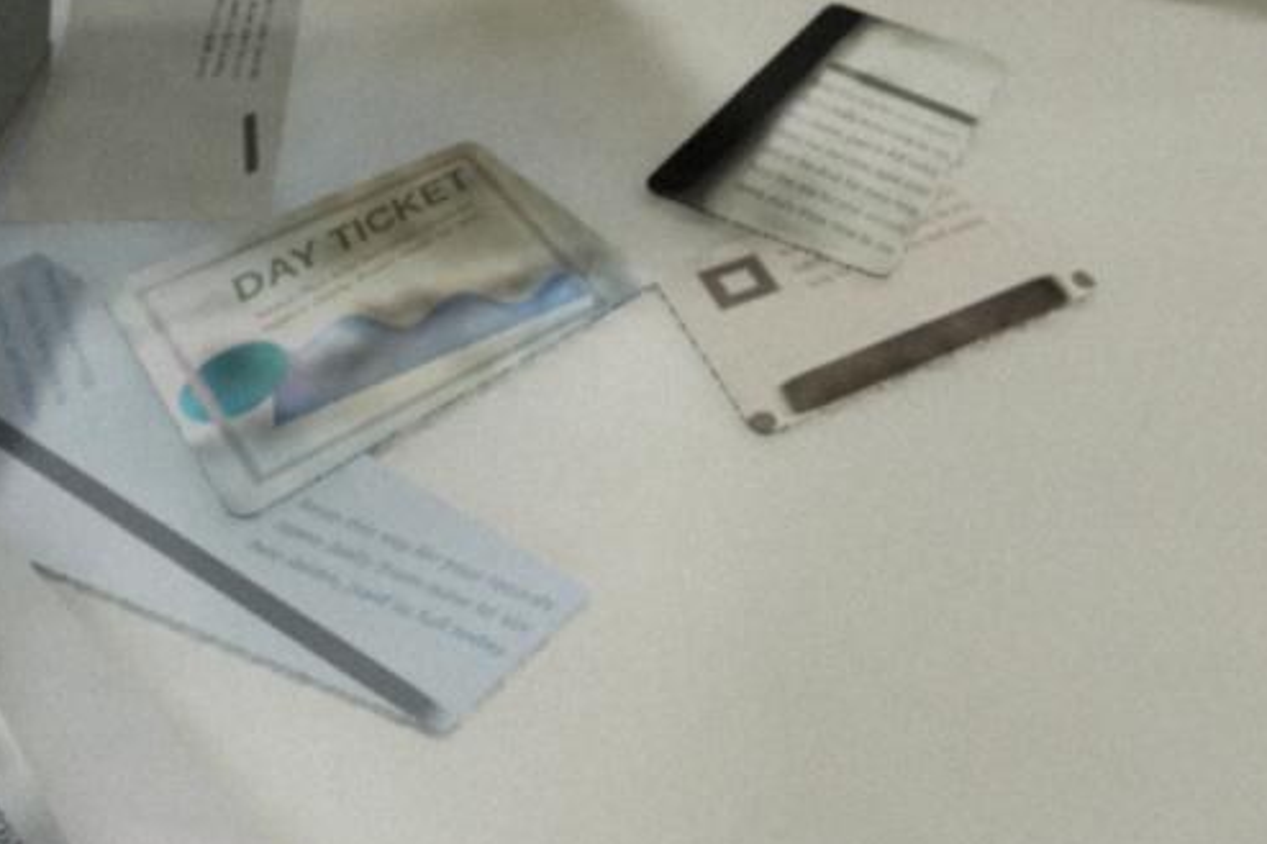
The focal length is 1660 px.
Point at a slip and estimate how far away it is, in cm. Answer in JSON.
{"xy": [173, 121], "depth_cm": 32.4}
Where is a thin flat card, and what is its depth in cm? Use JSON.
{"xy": [773, 165], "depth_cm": 33.1}
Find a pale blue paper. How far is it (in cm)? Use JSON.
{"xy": [452, 601], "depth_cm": 24.5}
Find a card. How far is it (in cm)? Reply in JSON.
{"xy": [383, 319], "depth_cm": 28.8}
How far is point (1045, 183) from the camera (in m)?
0.339
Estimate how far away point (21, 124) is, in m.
0.321
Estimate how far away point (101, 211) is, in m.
0.302
